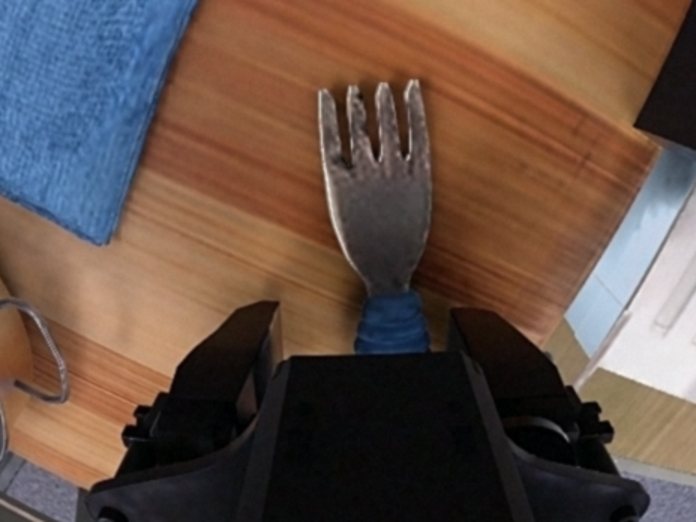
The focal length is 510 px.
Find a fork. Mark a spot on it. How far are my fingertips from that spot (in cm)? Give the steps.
Where the fingertips would meet: pixel (363, 340), depth ≈ 13.6 cm
Fork: pixel (393, 225), depth ≈ 12.4 cm
Forward = object depth − fingertip depth = 12.4 − 13.6 = -1.2 cm
Right of the fingertips ≈ 0.7 cm
Down from the fingertips ≈ -3.1 cm
Distance = √(forward² + right² + down²) = √((-1.2)² + 0.7² + (-3.1)²) = 3.4 cm
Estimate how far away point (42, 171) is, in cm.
11.8
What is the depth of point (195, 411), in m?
0.086
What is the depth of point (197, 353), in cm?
10.1
